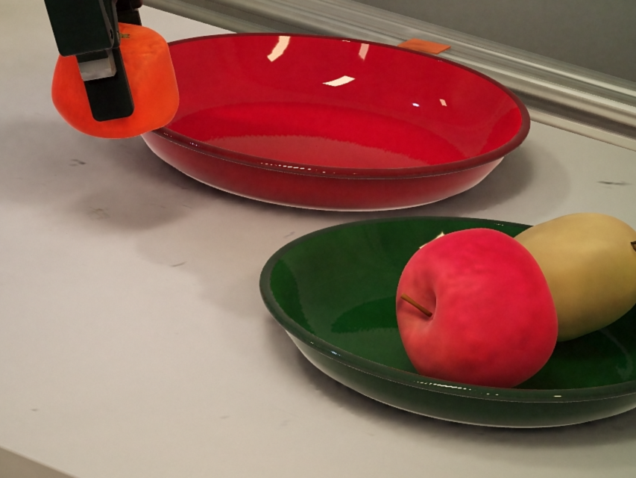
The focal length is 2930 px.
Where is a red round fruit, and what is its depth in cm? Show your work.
Position in the image: (457, 284)
Edge pixels: (395, 308), (555, 308)
Size in the image = 555 - 395 = 160 px
True size: about 7.6 cm
Depth = focal length * true size / size in the image = 2930 * 7.6 / 160 = 139.2 cm
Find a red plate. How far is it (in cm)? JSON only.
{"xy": [229, 114], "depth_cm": 178.5}
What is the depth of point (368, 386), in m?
1.39
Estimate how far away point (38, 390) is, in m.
1.39
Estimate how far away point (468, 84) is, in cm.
179.4
